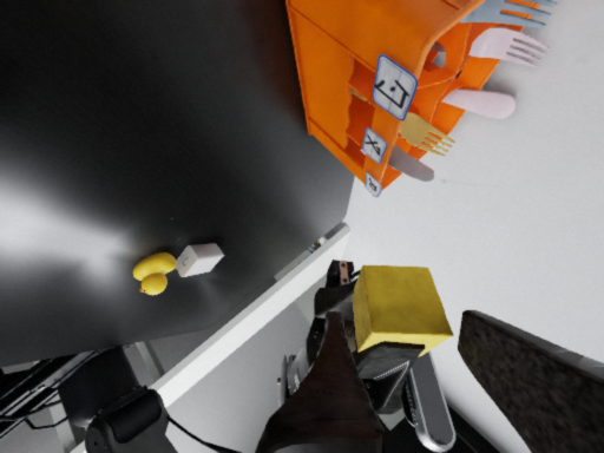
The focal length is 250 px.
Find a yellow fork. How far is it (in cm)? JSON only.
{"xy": [411, 124], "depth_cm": 24.4}
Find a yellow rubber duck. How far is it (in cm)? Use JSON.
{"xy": [146, 267], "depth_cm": 30.9}
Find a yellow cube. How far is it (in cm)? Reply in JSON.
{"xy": [399, 312], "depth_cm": 11.1}
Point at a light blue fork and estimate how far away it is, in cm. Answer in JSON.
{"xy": [492, 7], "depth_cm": 14.5}
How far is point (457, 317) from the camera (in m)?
0.723
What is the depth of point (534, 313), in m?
0.419
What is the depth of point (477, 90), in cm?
24.7
